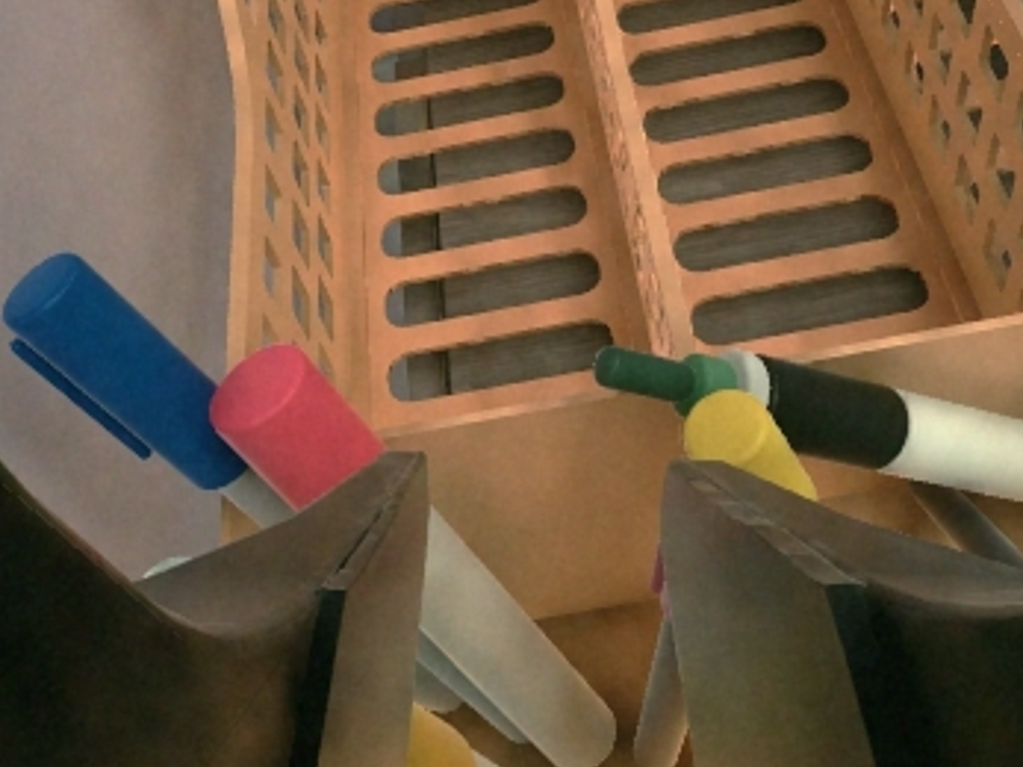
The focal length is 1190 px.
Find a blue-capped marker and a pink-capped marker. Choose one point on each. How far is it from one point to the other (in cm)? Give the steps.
Blue-capped marker: at (54, 305), depth ≈ 16.3 cm
Pink-capped marker: at (455, 606), depth ≈ 20.6 cm
Offset in the image plane ≈ 7.3 cm
Depth offset = 20.6 − 16.3 = 4.3 cm
Distance = √(offset in the image plane² + depth offset²) = √(7.3² + 4.3²) = 8.5 cm
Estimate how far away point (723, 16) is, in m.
0.38
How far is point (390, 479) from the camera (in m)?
0.11
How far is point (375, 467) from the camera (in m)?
0.12
